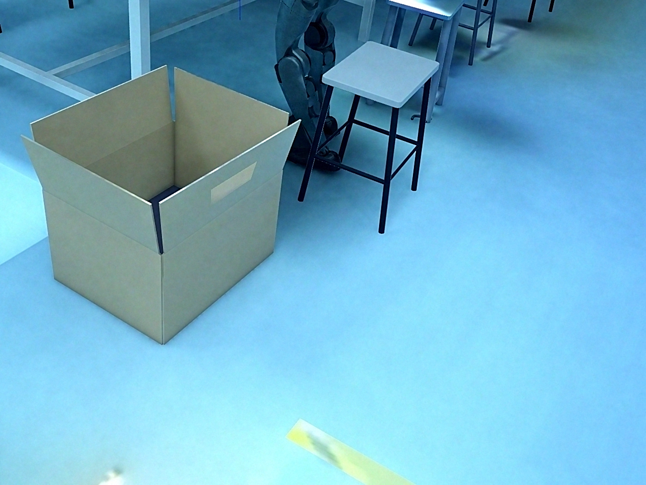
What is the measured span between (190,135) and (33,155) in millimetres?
515

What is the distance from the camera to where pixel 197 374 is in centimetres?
163.6

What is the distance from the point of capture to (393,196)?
2339 mm

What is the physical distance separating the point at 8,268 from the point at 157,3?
199.3cm

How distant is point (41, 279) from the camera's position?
71.42 inches

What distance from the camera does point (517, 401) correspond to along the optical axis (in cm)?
169.9

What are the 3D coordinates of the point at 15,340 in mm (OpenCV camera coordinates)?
(-720, 229, 1644)

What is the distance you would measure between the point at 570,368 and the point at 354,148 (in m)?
1.123

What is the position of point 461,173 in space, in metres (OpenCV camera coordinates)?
(0.494, -0.247, 2.514)

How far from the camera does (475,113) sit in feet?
9.557

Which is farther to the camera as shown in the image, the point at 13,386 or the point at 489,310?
the point at 489,310

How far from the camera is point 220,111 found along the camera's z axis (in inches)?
73.33

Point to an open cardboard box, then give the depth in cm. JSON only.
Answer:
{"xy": [210, 147], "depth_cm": 195.3}

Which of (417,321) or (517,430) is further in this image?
(417,321)

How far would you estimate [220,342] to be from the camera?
1.724m

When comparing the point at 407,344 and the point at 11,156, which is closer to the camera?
the point at 407,344

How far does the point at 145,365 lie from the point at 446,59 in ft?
5.859

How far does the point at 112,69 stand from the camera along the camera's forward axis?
279.3cm

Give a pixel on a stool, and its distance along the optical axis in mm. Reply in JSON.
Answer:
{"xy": [479, 4], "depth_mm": 3152}
